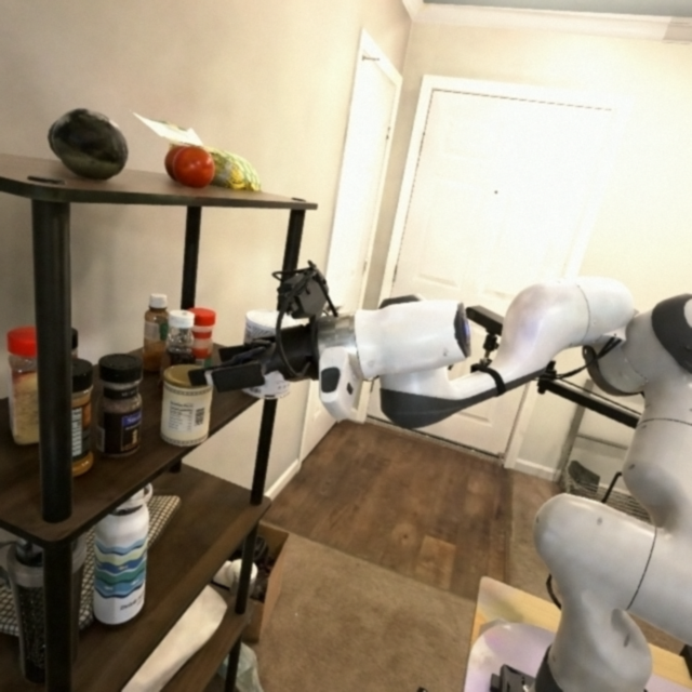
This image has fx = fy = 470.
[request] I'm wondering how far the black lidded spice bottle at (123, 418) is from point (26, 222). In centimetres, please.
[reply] Around 43.3 centimetres, point to point.
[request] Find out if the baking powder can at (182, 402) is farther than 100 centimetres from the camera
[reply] nope
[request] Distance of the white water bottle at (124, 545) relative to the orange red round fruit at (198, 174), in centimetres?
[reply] That's roughly 56.0 centimetres.
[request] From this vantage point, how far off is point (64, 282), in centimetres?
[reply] The depth is 42.4 centimetres.
